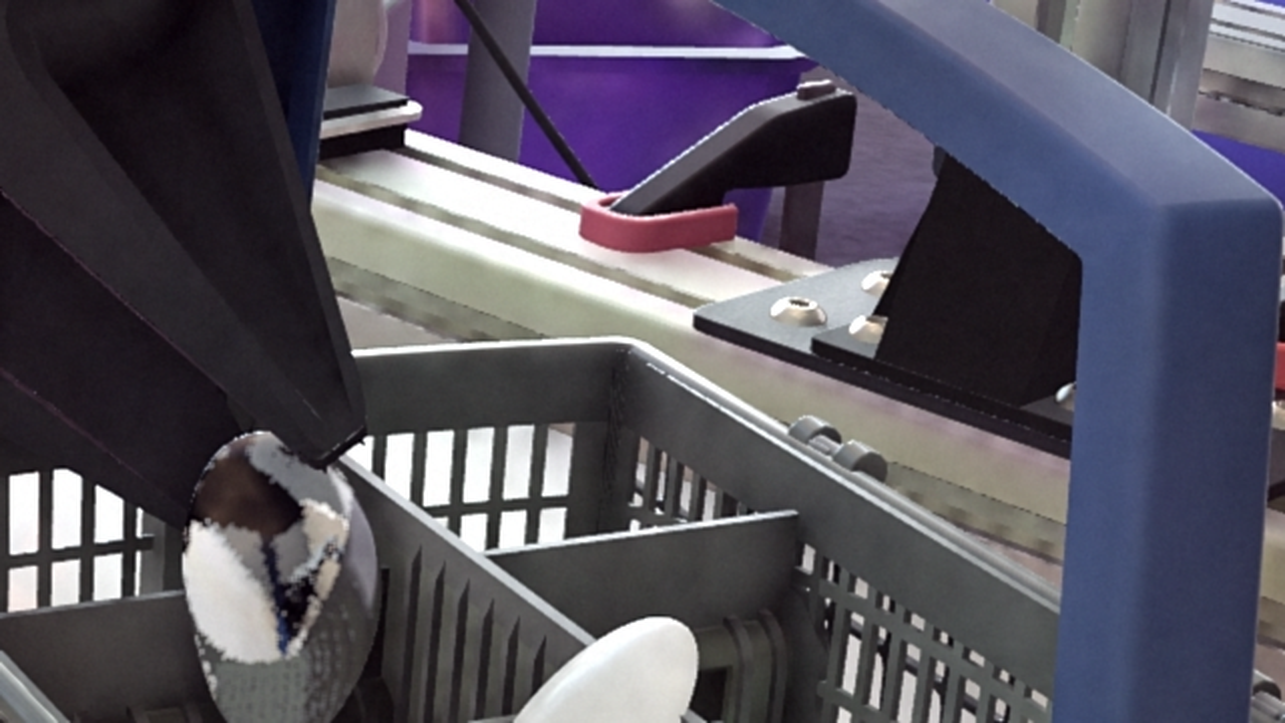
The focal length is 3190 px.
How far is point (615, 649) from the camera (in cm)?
39.6
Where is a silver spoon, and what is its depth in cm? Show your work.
Pixel: (274, 553)
Endpoints: (184, 577), (380, 577)
Span in the image = 380 - 184 = 196 px
Physical span ≈ 2.8 cm
Depth = focal length · physical span / span in the image = 3190 · 2.8 / 196 = 45.6 cm
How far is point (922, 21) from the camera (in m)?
0.329
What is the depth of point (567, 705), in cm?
39.3
